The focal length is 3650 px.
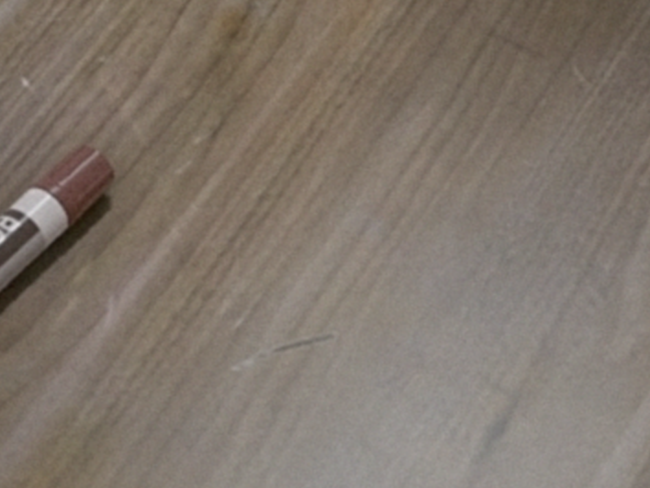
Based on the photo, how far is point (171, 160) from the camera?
4.235 ft

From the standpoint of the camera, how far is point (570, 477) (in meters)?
1.216

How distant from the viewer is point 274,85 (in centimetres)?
131.6

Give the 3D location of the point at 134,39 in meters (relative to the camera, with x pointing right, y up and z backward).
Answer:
(-0.069, 0.074, -1.325)

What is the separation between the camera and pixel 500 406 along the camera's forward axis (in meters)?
1.232

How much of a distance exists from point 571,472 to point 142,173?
0.627ft

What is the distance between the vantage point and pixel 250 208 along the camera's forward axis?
50.37 inches

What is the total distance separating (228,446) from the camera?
1215 millimetres

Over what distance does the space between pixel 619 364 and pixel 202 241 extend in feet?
0.495

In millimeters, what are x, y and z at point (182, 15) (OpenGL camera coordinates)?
(-52, 84, -1334)

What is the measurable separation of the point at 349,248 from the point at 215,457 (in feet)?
0.332

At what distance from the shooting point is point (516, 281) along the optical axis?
1.266 metres

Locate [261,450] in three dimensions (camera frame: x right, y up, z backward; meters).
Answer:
(-0.021, -0.069, -1.215)

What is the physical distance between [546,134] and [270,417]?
0.531 feet

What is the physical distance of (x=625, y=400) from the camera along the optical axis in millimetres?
1237

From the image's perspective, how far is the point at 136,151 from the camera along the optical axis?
4.240ft
